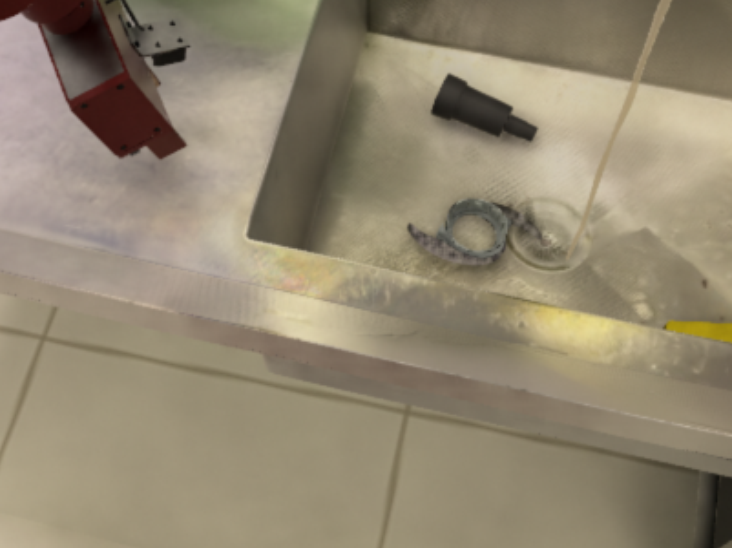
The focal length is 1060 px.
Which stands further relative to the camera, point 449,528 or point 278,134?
point 449,528

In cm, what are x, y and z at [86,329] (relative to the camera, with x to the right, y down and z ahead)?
(-45.6, 9.1, 172.8)

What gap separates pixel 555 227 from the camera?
1.13m

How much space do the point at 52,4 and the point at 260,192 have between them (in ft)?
0.85

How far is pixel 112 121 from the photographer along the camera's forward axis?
2.211ft

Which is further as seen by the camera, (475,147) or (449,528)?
(449,528)

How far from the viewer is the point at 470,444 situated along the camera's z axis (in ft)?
5.43

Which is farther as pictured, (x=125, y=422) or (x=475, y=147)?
(x=125, y=422)

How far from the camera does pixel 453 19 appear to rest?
1.16 metres

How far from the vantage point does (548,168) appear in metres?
1.14

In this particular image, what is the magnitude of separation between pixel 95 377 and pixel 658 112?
97.7 centimetres

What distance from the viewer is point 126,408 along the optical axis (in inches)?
65.82

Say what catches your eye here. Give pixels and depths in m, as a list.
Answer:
- grey food processor blade [508, 216]: 1.111 m
- dark stepped cylinder [462, 99]: 1.129 m

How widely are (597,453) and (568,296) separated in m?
0.64

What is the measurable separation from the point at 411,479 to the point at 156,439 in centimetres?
39.9

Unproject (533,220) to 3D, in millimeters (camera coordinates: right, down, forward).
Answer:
(178, -57, 1132)

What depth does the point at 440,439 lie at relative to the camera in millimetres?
1657

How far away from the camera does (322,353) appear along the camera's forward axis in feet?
2.59
